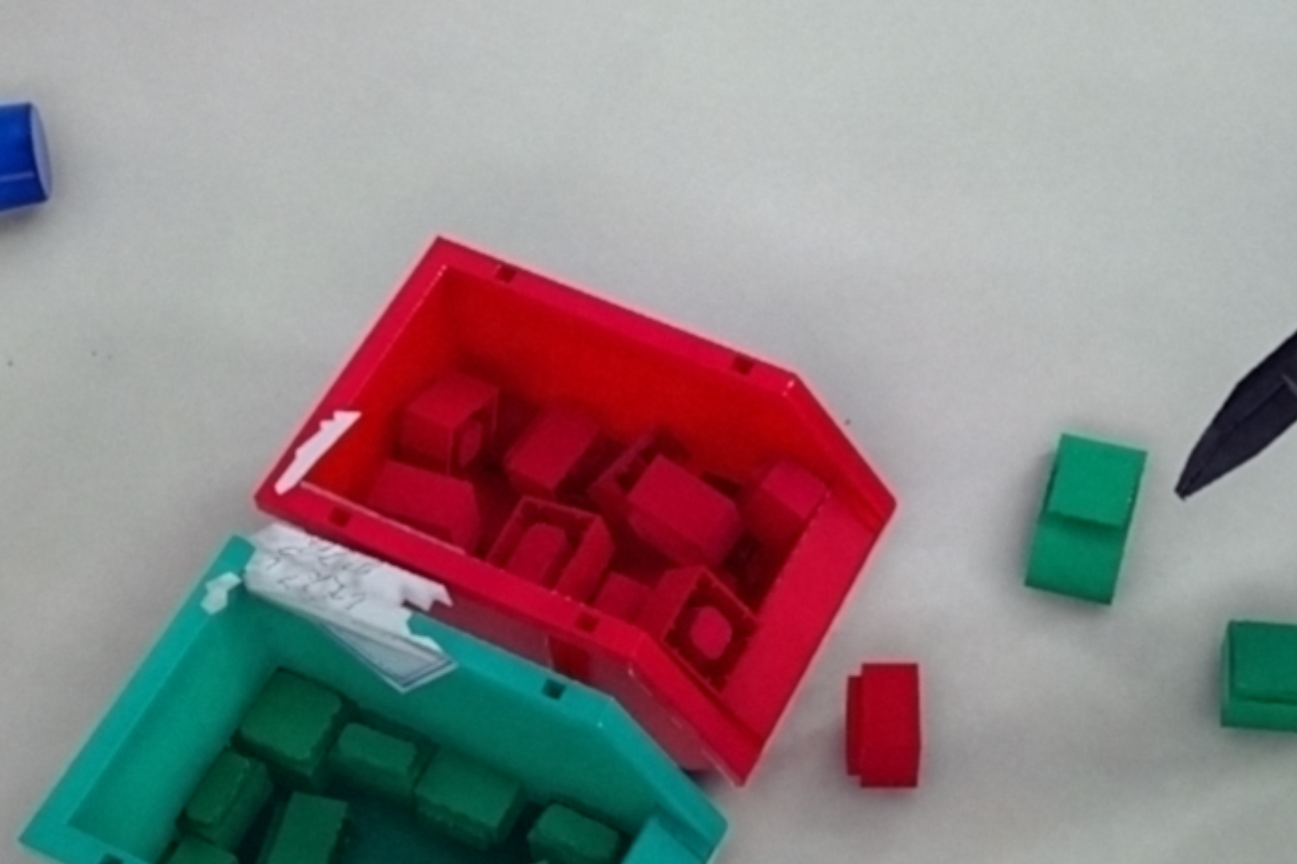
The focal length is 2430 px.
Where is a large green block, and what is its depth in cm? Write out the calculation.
Position in the image: (1083, 570)
Edge pixels: (1066, 594), (1104, 441)
Apparent span = sqrt((1104 - 1066)^2 + (594 - 441)^2) = 158 px
Physical span: about 5.8 cm
Distance from the camera = focal length * physical span / apparent span = 2430 * 5.8 / 158 = 89.2 cm
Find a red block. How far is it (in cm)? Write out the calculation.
Position in the image: (790, 502)
Edge pixels: (747, 477), (801, 521)
Apparent span = sqrt((801 - 747)^2 + (521 - 477)^2) = 70 px
Physical span: about 2.3 cm
Distance from the camera = focal length * physical span / apparent span = 2430 * 2.3 / 70 = 79.8 cm
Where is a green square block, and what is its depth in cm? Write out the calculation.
Position in the image: (1275, 672)
Edge pixels: (1271, 621), (1271, 731)
Apparent span = 731 - 621 = 110 px
Physical span: about 3.7 cm
Distance from the camera = focal length * physical span / apparent span = 2430 * 3.7 / 110 = 81.7 cm
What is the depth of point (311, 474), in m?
0.783
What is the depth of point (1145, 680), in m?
0.821
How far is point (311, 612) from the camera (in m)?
0.758
